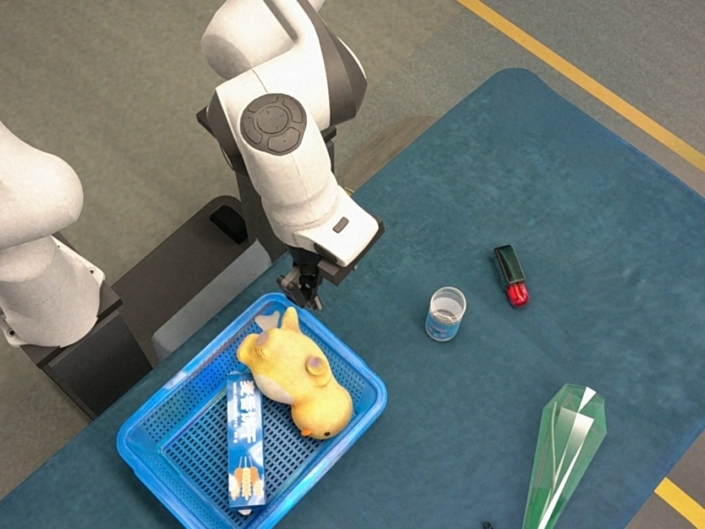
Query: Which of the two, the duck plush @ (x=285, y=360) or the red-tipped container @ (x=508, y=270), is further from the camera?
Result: red-tipped container
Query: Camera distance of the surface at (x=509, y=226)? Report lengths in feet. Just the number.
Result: 5.0
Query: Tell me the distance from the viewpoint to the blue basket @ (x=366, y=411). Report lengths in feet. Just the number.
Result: 4.2
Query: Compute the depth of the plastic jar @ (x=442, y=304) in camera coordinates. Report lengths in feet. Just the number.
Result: 4.5
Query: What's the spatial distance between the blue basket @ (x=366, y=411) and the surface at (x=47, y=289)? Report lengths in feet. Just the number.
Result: 1.7
